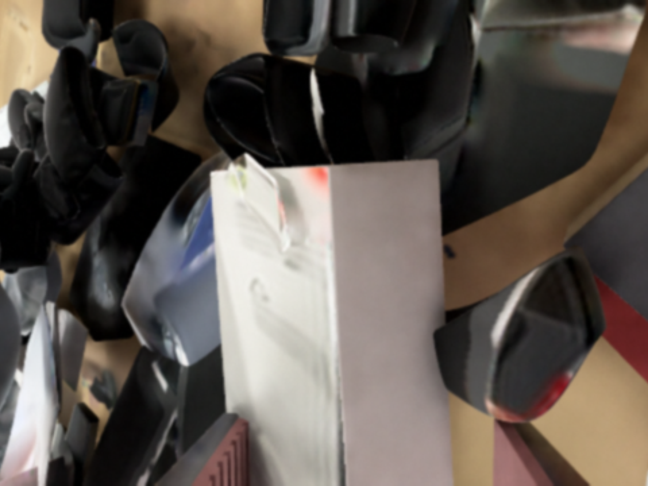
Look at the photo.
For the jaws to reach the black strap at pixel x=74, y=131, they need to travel thirteen centimetres left, nine centimetres up and eight centimetres forward.
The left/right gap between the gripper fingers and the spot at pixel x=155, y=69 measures eleven centimetres left.
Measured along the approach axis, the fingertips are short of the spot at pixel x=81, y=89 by ten centimetres.
